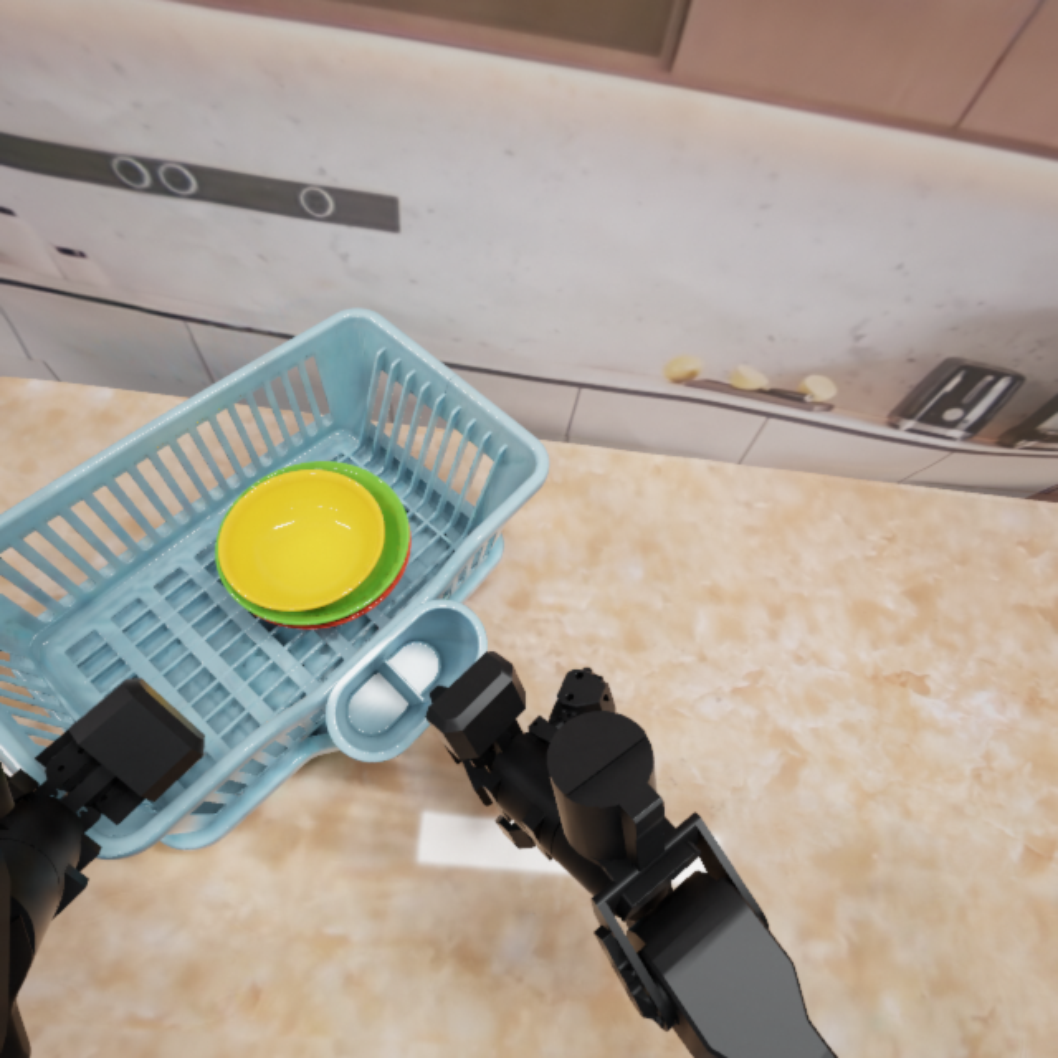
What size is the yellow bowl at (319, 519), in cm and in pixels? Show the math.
True size ≈ 14.6 cm
Edges: (226, 578), (376, 503)
Size in pixels = √((376 - 226)² + (578 - 503)²) = 168 px
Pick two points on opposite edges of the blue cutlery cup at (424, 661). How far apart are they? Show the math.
True size ≈ 14.9 cm
Edges: (339, 747), (474, 612)
Size in pixels = √((474 - 339)² + (747 - 612)²) = 191 px
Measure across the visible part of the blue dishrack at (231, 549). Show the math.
True size ≈ 27.9 cm
Edges: (139, 428), (334, 684)
Size in pixels = √((334 - 139)² + (684 - 428)²) = 322 px
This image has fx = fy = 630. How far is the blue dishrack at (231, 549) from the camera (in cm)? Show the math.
Depth = focal length × true size / size in pixels = 630 × 27.9 / 322 = 54.6 cm
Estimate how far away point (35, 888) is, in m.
0.262
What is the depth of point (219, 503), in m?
0.653
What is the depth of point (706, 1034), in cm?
30.3
